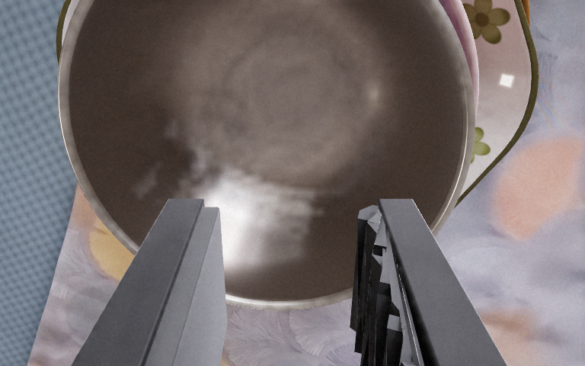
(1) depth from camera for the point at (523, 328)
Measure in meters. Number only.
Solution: 0.303
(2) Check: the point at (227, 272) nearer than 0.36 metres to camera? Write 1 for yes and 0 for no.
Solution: 1
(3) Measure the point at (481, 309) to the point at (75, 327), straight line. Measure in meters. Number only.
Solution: 0.274
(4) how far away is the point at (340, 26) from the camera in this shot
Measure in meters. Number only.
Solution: 0.180
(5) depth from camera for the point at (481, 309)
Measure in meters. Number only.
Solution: 0.301
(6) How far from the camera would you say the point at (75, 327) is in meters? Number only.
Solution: 0.353
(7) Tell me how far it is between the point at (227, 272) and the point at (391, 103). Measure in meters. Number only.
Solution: 0.086
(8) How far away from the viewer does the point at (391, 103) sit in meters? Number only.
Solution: 0.183
